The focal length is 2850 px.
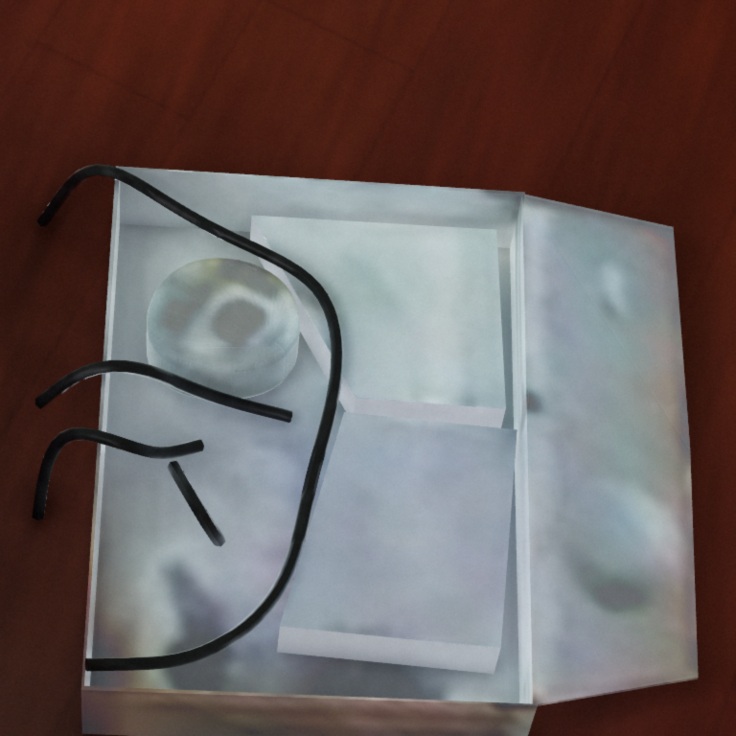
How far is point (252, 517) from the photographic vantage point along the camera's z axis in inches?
70.77

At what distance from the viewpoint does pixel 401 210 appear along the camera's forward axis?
187.1 cm

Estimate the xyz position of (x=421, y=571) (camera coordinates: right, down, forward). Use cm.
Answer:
(3.2, 12.4, 174.3)

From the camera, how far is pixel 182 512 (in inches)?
70.71

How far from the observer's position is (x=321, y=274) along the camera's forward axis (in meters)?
1.847

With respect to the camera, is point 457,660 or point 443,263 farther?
point 443,263

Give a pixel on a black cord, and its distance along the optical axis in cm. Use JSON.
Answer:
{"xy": [143, 187], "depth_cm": 182.6}

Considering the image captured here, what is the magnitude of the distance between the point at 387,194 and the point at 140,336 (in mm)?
186

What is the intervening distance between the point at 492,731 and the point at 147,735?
20.8 cm

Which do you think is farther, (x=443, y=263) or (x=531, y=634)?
(x=443, y=263)

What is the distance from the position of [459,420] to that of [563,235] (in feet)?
0.454

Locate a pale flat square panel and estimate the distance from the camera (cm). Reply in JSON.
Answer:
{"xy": [435, 302], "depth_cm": 184.3}

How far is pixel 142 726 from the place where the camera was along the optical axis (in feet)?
5.615

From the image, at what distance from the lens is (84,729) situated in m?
1.717

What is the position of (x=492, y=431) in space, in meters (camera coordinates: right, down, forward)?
(0.078, 0.040, 1.794)

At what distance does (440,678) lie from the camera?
69.01 inches

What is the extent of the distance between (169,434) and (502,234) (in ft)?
0.862

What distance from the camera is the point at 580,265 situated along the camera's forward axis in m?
1.838
